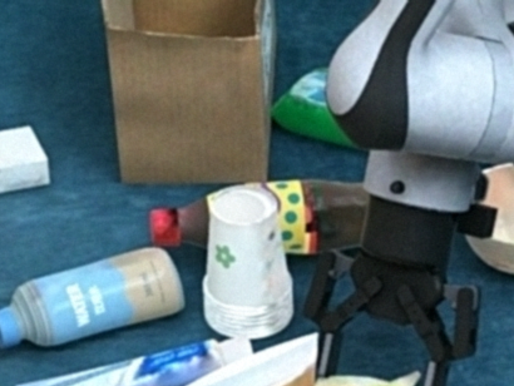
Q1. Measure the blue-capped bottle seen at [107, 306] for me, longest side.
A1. Looks like 0.14 metres.

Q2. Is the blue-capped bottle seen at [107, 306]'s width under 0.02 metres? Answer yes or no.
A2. No.

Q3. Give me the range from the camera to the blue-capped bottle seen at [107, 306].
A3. Roughly 3.10 metres.

